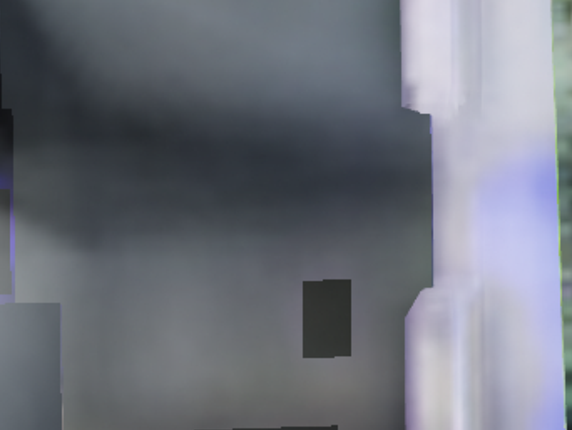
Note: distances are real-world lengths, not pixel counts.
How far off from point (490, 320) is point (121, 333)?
0.040 metres

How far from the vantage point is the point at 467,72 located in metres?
0.117

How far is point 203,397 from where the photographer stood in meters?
0.120

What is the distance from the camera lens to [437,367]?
0.116 metres

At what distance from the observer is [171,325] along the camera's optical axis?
11.9 centimetres

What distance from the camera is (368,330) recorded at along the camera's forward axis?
11.9cm

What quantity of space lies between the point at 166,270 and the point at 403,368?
0.028 metres

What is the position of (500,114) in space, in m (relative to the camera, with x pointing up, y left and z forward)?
(0.011, -0.024, 0.120)

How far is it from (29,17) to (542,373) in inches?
2.66

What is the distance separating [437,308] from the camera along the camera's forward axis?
117mm

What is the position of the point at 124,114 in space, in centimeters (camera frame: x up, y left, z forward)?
(1.1, 1.7, 11.8)

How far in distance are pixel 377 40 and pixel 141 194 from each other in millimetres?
30

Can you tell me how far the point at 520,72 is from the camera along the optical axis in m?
0.120

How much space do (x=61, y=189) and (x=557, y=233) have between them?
0.054m

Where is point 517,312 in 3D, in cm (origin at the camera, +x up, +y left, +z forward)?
(-1.1, -2.6, 12.2)

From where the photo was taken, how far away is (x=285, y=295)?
11.9 cm

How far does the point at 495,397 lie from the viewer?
12.3 centimetres
